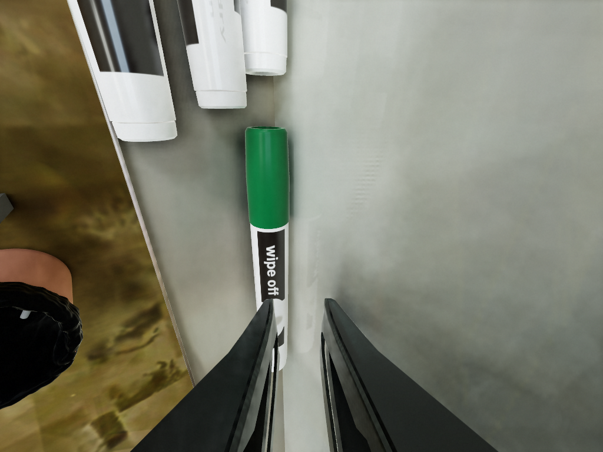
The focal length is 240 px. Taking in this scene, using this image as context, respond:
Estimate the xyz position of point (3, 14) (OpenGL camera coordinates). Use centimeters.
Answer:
(-63.2, 45.0, -49.9)

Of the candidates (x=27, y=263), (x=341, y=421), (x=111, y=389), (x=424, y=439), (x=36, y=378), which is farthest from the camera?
(x=111, y=389)

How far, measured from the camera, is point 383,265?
0.235 ft

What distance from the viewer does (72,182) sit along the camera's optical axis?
0.661 metres

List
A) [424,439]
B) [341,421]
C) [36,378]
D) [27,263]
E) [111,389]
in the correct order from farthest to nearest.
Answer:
1. [111,389]
2. [27,263]
3. [36,378]
4. [341,421]
5. [424,439]

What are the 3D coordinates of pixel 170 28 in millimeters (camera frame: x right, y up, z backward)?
(-39, 59, -70)

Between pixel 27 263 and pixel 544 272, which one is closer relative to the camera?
pixel 544 272

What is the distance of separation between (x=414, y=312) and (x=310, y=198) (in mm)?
53

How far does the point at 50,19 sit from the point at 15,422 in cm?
124.1

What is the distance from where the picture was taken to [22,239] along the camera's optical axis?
645 millimetres

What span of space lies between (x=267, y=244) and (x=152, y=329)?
3.731 ft

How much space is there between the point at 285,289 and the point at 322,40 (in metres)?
0.101

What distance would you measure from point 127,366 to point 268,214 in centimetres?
126.1

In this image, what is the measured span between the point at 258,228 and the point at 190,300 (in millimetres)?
48

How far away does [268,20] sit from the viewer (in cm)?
7.0

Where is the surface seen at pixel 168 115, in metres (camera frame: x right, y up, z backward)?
(-0.037, 0.031, -0.066)

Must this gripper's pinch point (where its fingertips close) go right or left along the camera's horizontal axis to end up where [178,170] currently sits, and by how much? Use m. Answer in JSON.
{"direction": "left", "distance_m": 0.043}

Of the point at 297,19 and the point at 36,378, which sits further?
the point at 36,378

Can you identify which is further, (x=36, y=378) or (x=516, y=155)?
(x=36, y=378)

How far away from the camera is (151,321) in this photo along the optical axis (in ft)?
3.131

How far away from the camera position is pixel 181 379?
1164mm

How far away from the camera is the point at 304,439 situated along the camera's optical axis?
7.02 inches

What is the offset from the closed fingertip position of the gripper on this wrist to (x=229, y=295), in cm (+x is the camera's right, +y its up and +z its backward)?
(-3.6, -0.1, -2.8)

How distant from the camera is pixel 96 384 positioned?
92.0 cm

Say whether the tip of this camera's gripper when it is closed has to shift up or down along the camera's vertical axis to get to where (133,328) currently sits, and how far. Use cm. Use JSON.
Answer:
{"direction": "down", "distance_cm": 36.9}

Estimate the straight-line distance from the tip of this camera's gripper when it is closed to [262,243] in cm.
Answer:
3.2

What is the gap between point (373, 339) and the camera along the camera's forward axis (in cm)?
8.4
